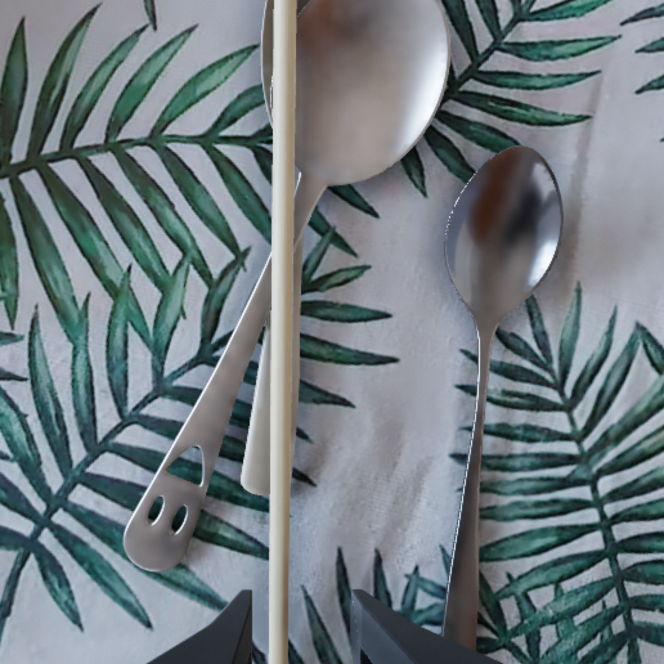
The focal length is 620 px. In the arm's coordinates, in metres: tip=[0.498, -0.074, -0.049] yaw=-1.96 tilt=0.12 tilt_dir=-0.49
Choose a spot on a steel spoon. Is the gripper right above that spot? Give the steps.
Steel spoon: pixel (521, 223)
Where the gripper would land: (295, 575)
Error right in the picture ≈ 0.062 m
Error up in the picture ≈ 0.099 m
Picture right, in the arm's axes = (cos(yaw), sin(yaw)) = (cos(-1.96), sin(-1.96)) = (-0.379, -0.925)
Picture up, in the arm's axes = (-sin(yaw), cos(yaw)) = (0.925, -0.379)
Move = error right * picture right + error up * picture up = 0.062 * (-0.379, -0.925) + 0.099 * (0.925, -0.379) = (0.068, -0.095) m
Target = tip + move = (0.498, -0.074) + (0.068, -0.095) = (0.566, -0.169) m
Distance to move = sqrt(0.068^2 + (-0.095)^2) = 0.117 m
Lined up (within 0.02 m)? 0.117 >= 0.02, so no
